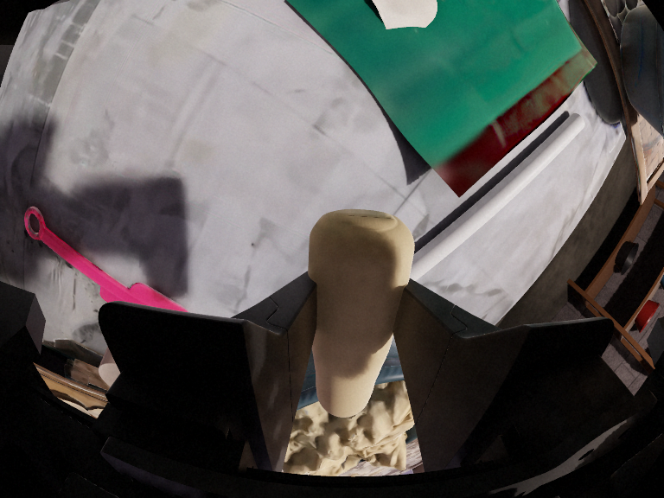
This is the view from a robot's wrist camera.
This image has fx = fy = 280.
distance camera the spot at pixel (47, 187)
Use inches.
5.7 in
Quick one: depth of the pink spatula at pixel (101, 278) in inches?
7.5 in
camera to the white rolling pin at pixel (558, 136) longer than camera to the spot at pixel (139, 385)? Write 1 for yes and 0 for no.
1
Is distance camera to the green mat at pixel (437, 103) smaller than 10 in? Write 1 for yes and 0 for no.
1
